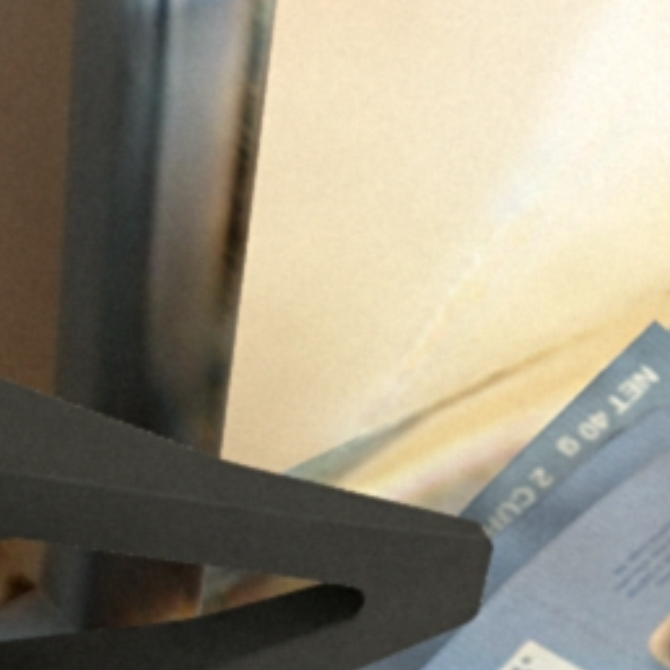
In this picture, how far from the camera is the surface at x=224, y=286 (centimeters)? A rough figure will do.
95 centimeters.
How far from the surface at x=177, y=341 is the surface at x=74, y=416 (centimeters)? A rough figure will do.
50 centimeters.
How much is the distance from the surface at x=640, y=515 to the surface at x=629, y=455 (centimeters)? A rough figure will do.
2 centimeters.
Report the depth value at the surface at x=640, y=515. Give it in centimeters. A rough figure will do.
82 centimeters.
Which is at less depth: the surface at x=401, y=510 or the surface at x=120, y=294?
The surface at x=401, y=510.
